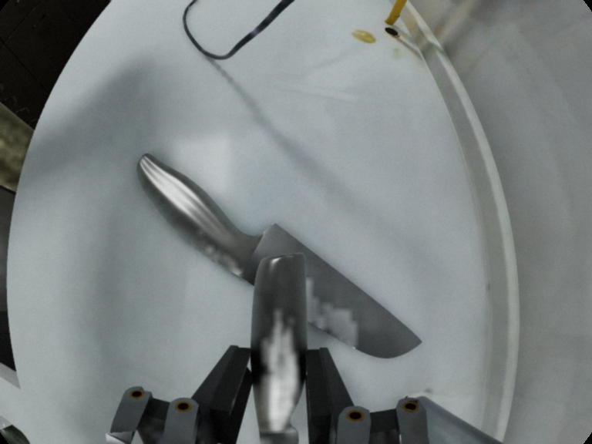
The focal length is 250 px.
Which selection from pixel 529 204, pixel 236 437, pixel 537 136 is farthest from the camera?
pixel 529 204

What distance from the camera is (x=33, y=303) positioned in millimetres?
160

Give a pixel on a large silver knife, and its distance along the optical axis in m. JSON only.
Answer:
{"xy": [176, 204], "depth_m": 0.181}

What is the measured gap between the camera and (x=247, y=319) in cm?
18.5

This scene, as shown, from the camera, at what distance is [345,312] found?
0.615 feet

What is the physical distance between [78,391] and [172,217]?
0.224 m

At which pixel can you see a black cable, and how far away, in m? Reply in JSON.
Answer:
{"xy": [247, 37], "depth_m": 0.139}

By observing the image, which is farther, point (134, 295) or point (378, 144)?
point (378, 144)

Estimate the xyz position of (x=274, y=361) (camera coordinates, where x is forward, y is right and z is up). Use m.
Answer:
(0.115, -0.011, -0.072)

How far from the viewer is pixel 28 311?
0.156 metres

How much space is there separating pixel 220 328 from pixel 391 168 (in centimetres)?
21.0

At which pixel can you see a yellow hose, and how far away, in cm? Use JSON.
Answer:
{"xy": [393, 15], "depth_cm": 26.8}

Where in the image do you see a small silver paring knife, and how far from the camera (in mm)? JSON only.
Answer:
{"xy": [281, 304], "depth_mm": 120}

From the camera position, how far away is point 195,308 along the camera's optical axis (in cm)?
18.3

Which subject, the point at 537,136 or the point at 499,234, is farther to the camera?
the point at 499,234

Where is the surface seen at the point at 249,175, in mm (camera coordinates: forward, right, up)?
(213, -41, 41)

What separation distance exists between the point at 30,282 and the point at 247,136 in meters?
0.306

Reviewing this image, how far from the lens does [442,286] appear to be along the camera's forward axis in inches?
8.02

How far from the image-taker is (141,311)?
0.177 meters

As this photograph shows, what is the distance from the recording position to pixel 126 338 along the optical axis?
169 millimetres

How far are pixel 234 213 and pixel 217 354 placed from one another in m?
0.117
